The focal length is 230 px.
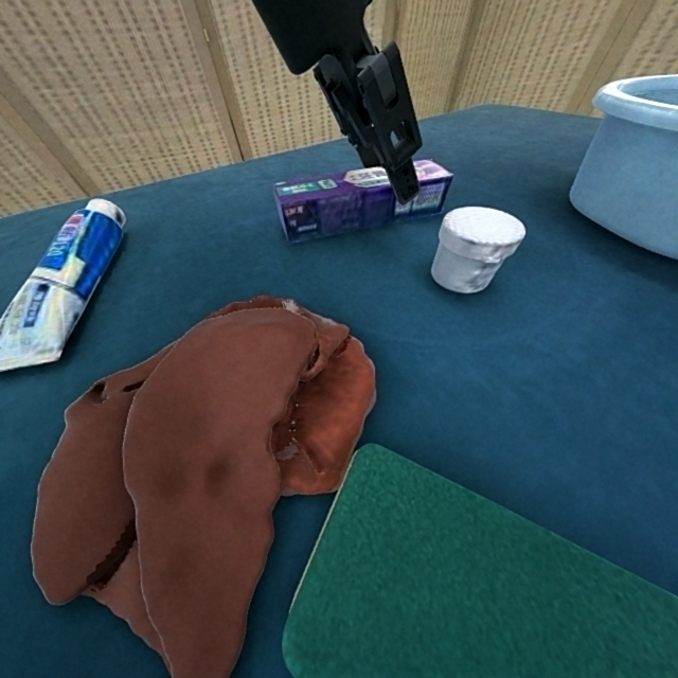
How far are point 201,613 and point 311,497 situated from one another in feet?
0.164

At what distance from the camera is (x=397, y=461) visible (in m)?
0.094

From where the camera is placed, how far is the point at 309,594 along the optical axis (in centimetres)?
7.2

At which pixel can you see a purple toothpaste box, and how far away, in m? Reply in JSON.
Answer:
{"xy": [343, 197], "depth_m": 0.225}

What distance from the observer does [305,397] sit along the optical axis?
0.131 m

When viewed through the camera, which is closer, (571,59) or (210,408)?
(210,408)

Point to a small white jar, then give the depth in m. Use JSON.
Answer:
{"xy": [469, 273], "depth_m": 0.173}

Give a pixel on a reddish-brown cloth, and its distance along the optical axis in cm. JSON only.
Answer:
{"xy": [210, 483], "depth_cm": 9.7}

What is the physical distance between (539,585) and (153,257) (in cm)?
34.6

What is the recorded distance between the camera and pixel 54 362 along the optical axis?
0.163m

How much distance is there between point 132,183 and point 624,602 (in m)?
1.208

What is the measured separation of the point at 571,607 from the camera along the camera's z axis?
0.224 ft

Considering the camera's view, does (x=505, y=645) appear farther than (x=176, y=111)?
No

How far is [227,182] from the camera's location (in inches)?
14.00

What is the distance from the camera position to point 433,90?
870 millimetres

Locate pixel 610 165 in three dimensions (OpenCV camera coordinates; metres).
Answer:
(0.254, -0.162, 0.213)

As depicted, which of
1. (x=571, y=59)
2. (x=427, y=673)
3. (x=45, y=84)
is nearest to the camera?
(x=427, y=673)

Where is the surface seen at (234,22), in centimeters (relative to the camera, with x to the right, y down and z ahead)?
(-27.6, -83.8, 60.6)

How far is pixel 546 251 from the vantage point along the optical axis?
222 mm

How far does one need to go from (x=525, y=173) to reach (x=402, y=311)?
35.5 cm
